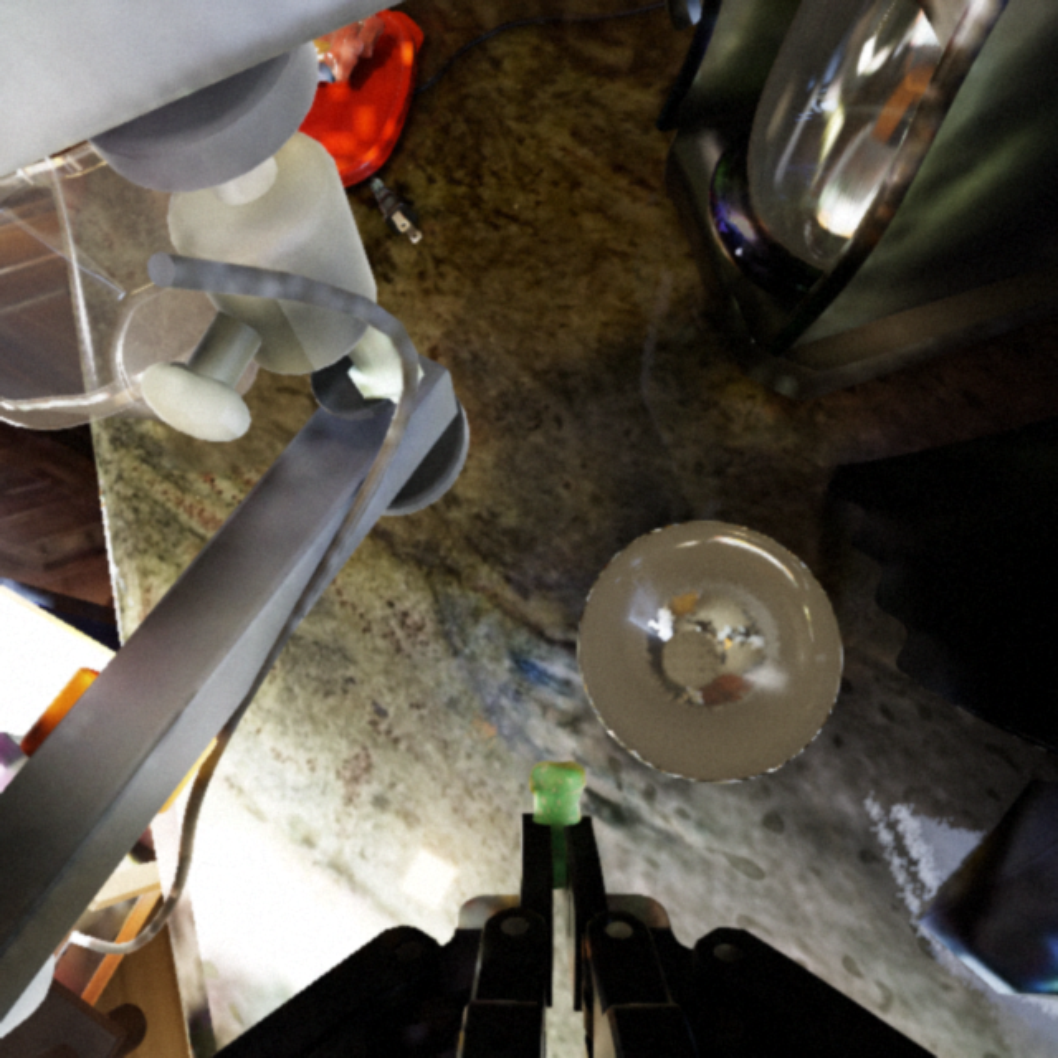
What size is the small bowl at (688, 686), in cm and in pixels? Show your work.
Real size ≈ 12.5 cm
Opposite edges: (577, 652), (842, 652)
Apparent size = 842 - 577 = 265 px
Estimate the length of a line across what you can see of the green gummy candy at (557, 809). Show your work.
Real size ≈ 2.9 cm
Opposite edges: (557, 762), (557, 888)
Apparent size = 888 - 762 = 126 px
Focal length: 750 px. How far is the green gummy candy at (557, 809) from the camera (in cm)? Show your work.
Depth = focal length × real size / apparent size = 750 × 2.9 / 126 = 17.3 cm
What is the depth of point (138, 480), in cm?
46.0
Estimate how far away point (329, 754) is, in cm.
40.8
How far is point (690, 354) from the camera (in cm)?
45.3
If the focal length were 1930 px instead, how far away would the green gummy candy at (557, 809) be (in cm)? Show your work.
Depth = focal length × real size / apparent size = 1930 × 2.9 / 126 = 44.4 cm
